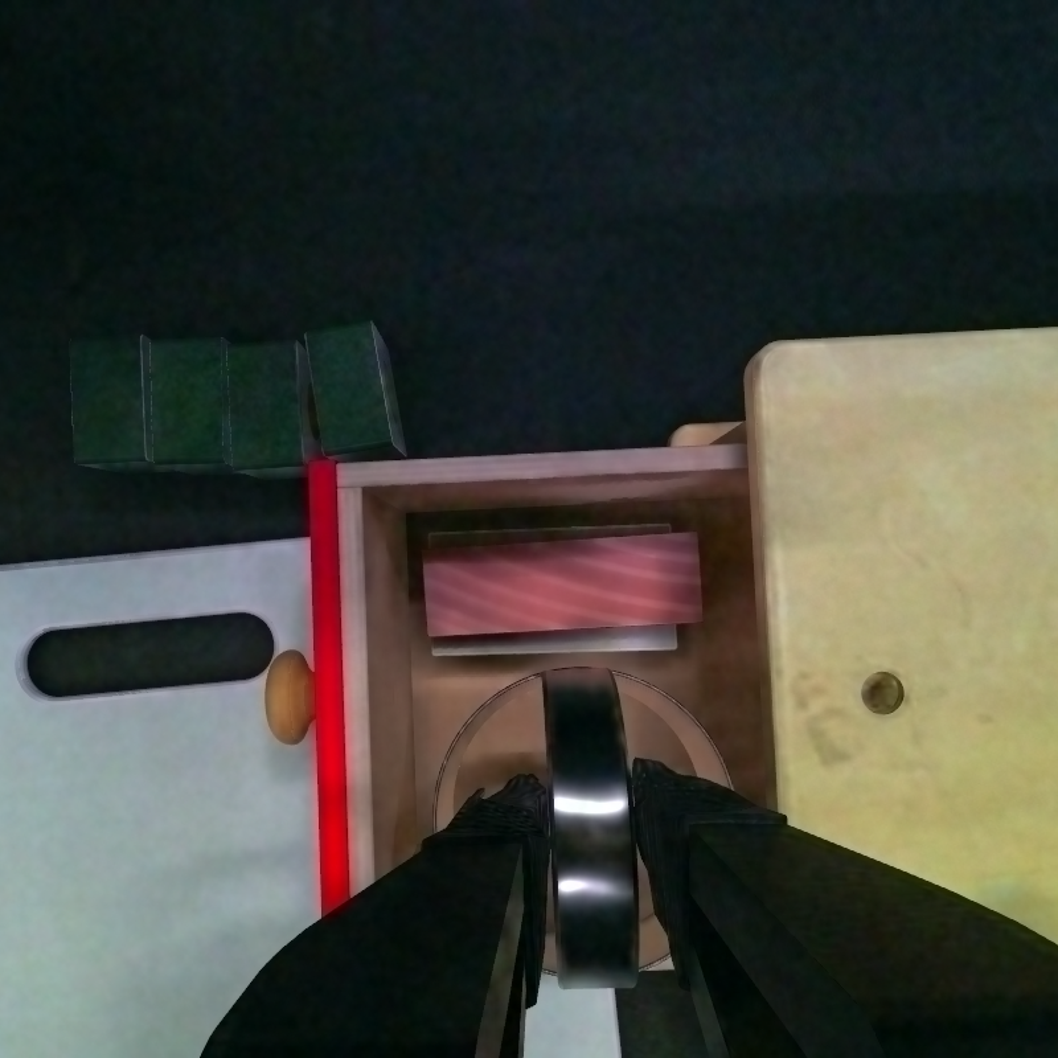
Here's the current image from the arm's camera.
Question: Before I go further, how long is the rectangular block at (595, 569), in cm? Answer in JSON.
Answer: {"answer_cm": 7.5}

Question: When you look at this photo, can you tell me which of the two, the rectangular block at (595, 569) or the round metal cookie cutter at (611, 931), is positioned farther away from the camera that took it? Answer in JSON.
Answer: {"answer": "rectangular block"}

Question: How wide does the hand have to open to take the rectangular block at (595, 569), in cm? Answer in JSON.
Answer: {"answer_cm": 2.4}

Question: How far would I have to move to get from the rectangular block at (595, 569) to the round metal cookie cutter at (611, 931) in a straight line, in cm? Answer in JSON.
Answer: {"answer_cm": 12.9}

